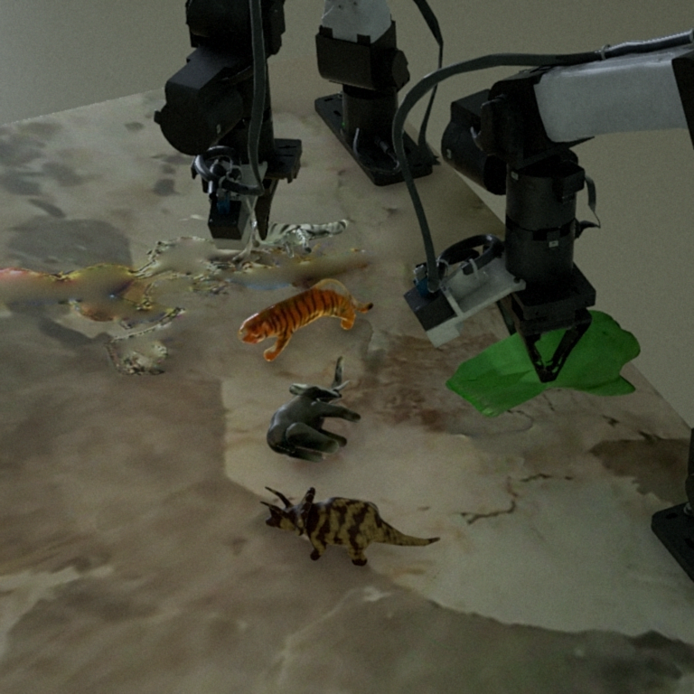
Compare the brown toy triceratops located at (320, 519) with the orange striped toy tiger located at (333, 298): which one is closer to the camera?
the brown toy triceratops
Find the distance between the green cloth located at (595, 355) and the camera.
approx. 1.44 m
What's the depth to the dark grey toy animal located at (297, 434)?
approx. 1.45 m
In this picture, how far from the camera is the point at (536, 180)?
approx. 1.32 m
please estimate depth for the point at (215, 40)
approx. 1.58 m
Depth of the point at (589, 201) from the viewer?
approx. 1.32 m
